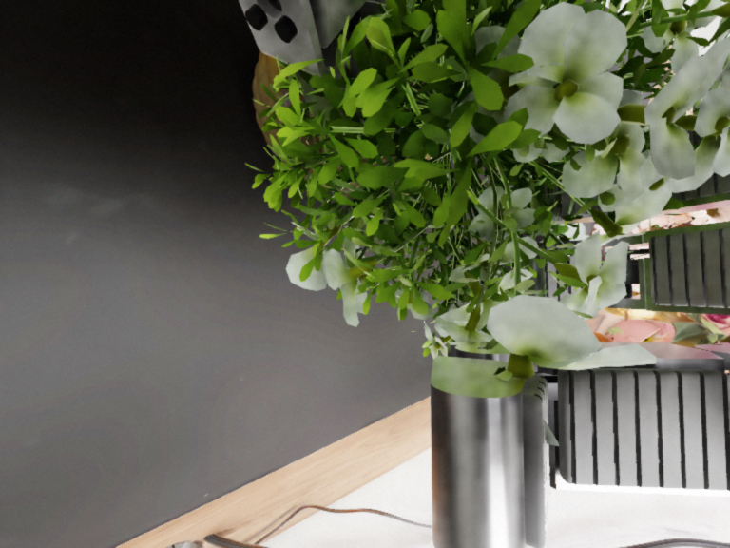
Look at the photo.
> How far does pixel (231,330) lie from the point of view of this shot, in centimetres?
~21.9 centimetres
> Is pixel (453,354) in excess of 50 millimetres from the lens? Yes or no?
yes
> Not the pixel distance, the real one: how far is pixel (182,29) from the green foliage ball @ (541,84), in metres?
~0.148 metres
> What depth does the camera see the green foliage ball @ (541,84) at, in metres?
~0.058 metres
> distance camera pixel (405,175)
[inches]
~2.4 inches
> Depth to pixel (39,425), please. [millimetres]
~182 millimetres
